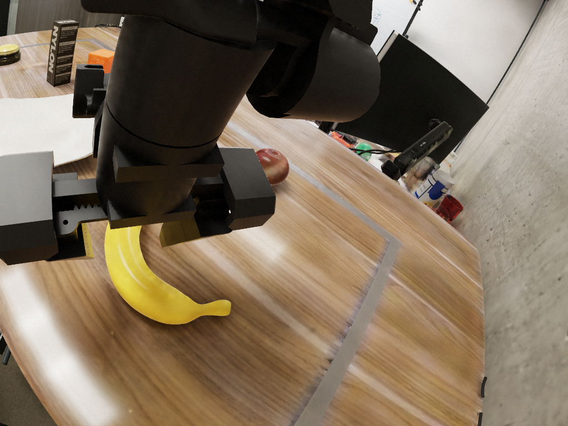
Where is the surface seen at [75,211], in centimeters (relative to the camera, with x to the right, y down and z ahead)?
(-11.3, -0.1, 13.0)

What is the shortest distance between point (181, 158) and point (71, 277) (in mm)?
193

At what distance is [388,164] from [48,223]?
74.6cm

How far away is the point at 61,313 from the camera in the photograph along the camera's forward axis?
7.06 inches

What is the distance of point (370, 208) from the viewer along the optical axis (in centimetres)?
51.6

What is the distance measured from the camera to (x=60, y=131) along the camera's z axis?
0.323 metres

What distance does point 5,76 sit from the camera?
0.364 metres

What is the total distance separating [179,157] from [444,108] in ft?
3.395

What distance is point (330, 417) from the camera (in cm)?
20.8

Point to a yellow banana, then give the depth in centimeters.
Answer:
(129, 283), 20.2 centimeters

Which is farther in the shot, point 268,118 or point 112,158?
point 268,118

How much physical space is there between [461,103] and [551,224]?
2.235 feet

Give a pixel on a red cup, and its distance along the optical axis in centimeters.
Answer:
(445, 212), 87.4 centimeters

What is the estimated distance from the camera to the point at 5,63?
388 mm

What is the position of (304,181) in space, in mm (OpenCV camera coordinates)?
(34, -53, 488)

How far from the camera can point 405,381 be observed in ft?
0.862

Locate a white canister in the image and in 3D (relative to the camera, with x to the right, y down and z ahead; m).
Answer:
(432, 193), at (0.541, -0.072, 0.958)

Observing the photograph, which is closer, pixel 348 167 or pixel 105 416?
pixel 105 416

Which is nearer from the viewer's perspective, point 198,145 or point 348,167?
point 198,145

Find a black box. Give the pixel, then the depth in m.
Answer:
[59, 47], 0.357 m

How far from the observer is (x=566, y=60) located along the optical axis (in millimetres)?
549
